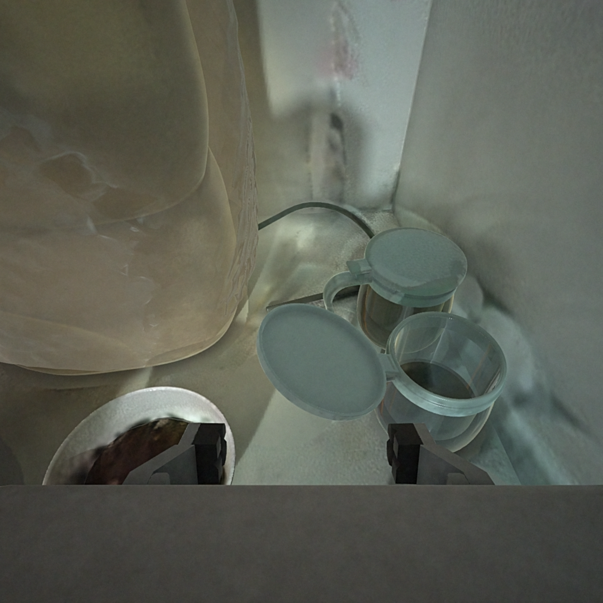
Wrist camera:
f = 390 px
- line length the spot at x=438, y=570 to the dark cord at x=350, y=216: 45 centimetres
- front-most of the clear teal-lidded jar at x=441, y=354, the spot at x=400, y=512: the spot at x=400, y=512
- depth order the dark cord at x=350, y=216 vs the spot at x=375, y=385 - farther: the dark cord at x=350, y=216
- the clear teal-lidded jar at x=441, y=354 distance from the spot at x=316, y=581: 27 centimetres
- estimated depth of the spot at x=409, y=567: 9 centimetres
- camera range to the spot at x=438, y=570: 9 centimetres
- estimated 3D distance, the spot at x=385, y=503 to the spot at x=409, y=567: 2 centimetres
